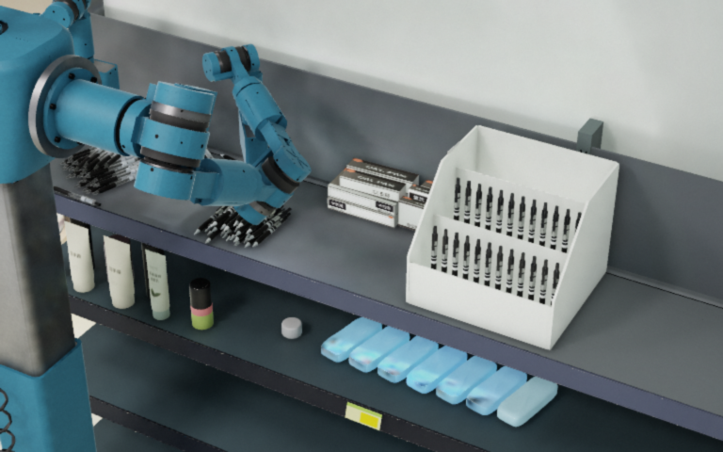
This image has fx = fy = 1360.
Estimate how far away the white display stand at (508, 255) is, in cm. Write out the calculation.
Physical size ≈ 37.9 cm
Edge pixels: (484, 328), (546, 143)
Size in the image = √((546 − 484)² + (328 − 143)²) = 195 px
Distance from the camera = focal length × physical size / size in the image = 1360 × 37.9 / 195 = 264.3 cm
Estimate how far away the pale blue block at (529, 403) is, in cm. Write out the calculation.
Physical size ≈ 6.1 cm
Edge pixels: (517, 389), (536, 412)
Size in the image = √((536 − 517)² + (412 − 389)²) = 30 px
Distance from the camera = focal length × physical size / size in the image = 1360 × 6.1 / 30 = 276.5 cm
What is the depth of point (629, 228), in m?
2.627
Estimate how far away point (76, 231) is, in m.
3.002
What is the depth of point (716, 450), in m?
2.648
